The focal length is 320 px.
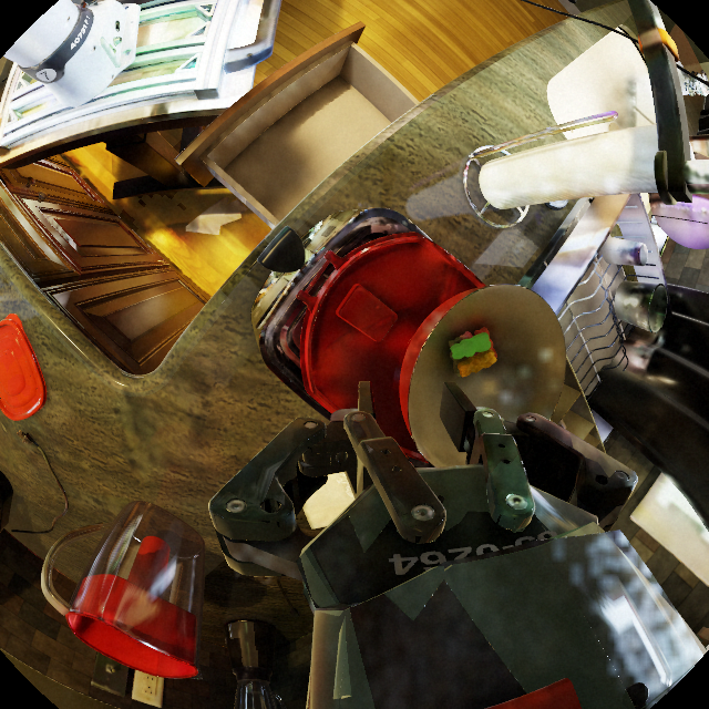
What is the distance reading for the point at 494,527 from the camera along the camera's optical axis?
6.7 cm

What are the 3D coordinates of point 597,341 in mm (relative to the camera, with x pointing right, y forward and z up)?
(476, 495, 25)

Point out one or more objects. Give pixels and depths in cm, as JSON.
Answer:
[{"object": "paper towel roll", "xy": [551, 168], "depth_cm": 25.2}, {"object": "pitcher", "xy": [162, 595], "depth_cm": 27.3}, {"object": "cabinet door", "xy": [104, 232], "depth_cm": 68.1}, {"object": "orange gummy sweet", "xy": [486, 359], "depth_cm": 21.0}, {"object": "green gummy sweet", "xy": [465, 349], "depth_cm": 20.7}]

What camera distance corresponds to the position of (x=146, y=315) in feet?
1.948

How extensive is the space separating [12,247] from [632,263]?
1035 mm

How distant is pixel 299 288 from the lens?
19.4 cm

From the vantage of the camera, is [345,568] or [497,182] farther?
[497,182]

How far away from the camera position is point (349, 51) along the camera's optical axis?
0.357 metres

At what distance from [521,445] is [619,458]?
0.525 meters

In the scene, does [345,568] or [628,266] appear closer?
[345,568]

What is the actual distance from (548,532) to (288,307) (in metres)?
0.178

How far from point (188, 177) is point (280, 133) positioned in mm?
603

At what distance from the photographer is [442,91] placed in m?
0.332

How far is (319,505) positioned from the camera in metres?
0.476

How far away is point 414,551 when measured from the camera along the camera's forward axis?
63mm

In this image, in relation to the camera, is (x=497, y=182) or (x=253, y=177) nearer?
(x=497, y=182)

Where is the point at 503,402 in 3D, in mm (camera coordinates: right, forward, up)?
(114, 223, -37)

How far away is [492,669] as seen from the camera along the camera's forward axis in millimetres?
21
